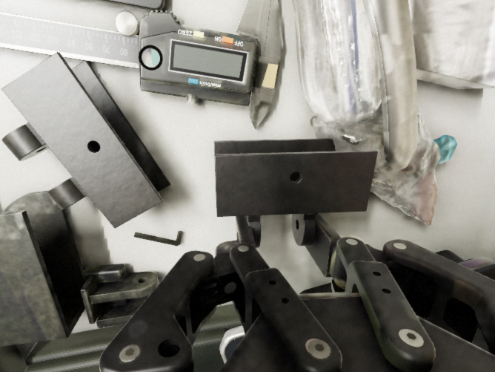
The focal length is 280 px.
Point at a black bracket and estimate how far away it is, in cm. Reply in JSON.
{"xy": [247, 171], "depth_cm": 12.9}
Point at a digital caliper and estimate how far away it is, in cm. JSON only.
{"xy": [159, 51], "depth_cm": 14.1}
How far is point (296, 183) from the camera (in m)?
0.133
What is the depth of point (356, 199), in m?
0.139
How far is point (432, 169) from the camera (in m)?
0.166
